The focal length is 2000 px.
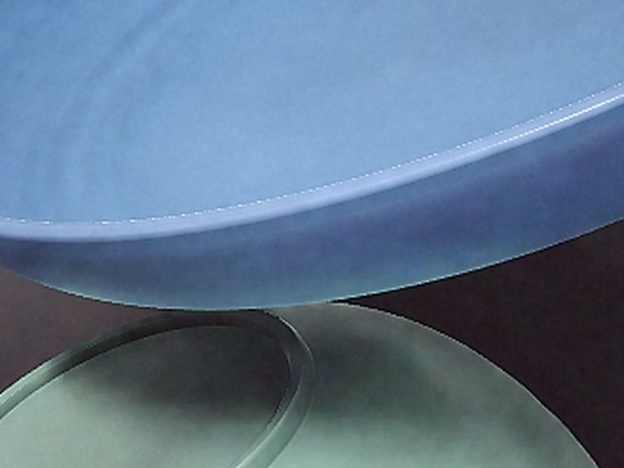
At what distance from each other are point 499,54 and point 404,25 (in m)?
0.028

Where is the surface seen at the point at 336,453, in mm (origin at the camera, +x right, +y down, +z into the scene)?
(3, 31, 279)

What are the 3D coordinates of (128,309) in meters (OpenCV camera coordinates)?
(-0.043, 0.018, 0.465)

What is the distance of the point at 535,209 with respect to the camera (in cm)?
22.8

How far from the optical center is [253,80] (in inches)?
12.98

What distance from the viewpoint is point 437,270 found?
0.785 feet

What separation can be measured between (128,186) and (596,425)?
0.322 ft

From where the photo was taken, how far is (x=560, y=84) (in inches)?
11.10

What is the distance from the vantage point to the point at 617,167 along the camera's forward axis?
0.225m

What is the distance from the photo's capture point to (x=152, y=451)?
11.41 inches

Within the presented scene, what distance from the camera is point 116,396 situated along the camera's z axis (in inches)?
12.13

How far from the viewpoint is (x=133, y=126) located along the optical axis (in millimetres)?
335

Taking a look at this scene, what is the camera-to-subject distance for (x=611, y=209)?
233 millimetres

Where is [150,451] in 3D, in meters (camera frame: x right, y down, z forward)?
(-0.023, 0.032, 0.290)
